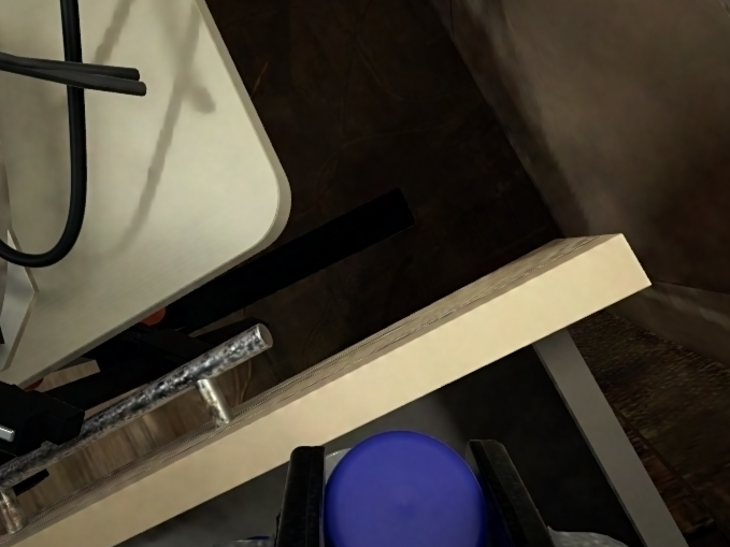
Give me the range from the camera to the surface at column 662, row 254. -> 443 mm
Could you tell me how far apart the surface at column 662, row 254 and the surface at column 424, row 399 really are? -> 284 mm
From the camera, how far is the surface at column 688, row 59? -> 261 mm
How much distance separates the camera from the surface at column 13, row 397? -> 224 mm
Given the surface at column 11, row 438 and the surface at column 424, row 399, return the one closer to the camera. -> the surface at column 11, row 438
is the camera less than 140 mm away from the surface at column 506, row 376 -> no
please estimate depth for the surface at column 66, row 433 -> 228 mm
